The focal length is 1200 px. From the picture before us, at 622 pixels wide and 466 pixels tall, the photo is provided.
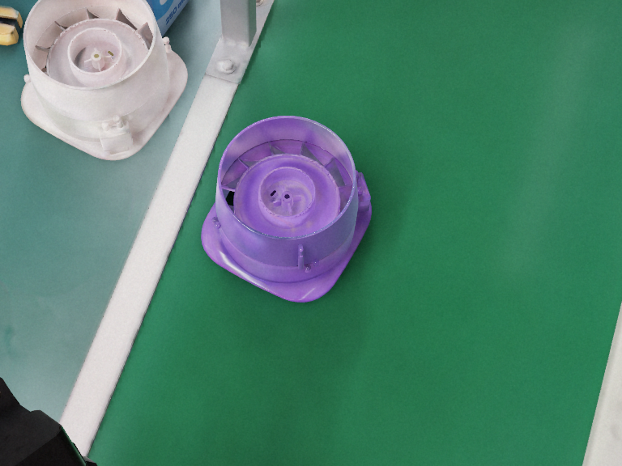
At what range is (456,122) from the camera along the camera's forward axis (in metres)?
1.159

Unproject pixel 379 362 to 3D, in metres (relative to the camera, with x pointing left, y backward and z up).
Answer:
(-0.060, -1.061, -0.115)

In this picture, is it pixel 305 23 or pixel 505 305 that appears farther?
pixel 305 23

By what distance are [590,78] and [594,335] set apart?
0.873ft

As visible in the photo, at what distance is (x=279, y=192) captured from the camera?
1.079 metres

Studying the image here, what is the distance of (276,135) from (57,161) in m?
0.213

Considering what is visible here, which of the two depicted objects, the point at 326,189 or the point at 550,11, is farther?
the point at 550,11

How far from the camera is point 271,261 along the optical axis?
1038mm

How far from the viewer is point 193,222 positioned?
1.112 meters

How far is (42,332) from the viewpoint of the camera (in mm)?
1062

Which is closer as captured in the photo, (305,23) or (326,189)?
(326,189)

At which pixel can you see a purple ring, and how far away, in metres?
[253,134], 1.061 metres

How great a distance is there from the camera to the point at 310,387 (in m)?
1.052

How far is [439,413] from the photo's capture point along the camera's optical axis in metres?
1.044

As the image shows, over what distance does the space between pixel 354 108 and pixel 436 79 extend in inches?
3.45

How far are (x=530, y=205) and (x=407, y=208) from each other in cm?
11.6

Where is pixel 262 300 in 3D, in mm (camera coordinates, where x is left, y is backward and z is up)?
(43, -1083, -61)

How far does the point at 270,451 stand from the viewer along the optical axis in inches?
40.49
